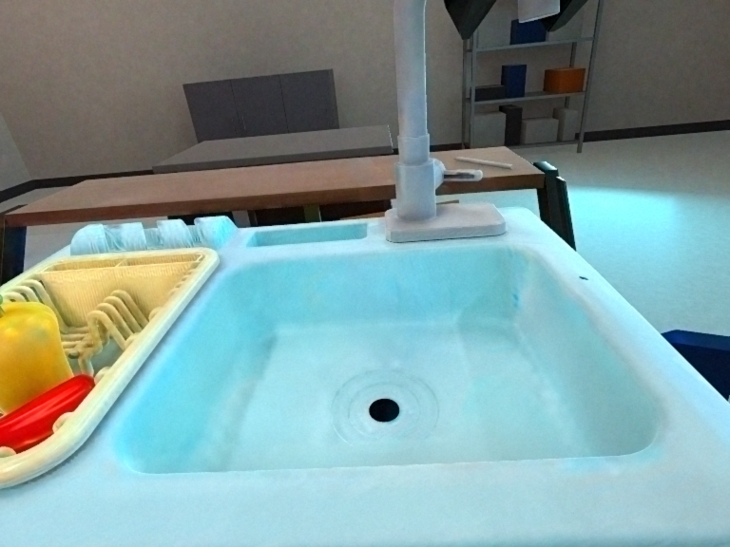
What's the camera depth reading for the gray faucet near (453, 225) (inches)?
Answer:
about 11.4 in
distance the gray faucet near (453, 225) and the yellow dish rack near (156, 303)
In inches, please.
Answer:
about 8.3 in
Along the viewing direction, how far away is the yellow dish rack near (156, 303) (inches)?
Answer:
about 11.1 in
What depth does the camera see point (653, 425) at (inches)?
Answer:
about 5.8 in
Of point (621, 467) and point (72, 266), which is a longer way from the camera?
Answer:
point (72, 266)
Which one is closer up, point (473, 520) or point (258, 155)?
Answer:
point (473, 520)
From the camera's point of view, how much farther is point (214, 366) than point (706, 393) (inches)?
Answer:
about 3.7 in
